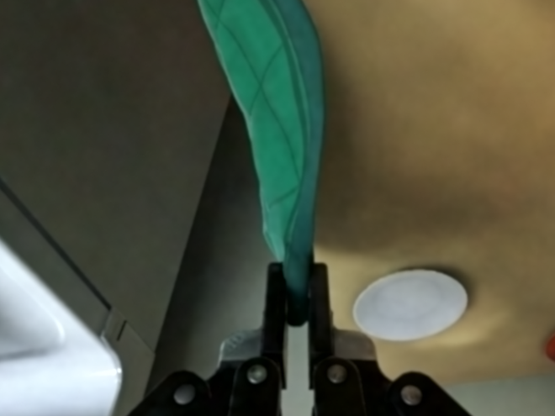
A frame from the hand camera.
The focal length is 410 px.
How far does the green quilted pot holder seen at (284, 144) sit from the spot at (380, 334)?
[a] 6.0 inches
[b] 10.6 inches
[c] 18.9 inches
b
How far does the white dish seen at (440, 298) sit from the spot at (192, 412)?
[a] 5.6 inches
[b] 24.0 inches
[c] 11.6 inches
c
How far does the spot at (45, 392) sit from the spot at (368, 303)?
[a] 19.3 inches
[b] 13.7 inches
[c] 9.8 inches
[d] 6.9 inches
b
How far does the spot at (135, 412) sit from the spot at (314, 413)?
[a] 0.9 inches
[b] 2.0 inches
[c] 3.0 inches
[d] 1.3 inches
b
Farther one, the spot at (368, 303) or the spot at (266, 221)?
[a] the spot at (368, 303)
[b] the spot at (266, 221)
a
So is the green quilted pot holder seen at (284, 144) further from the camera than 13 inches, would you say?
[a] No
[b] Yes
a
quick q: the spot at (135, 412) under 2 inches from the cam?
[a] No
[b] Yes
a
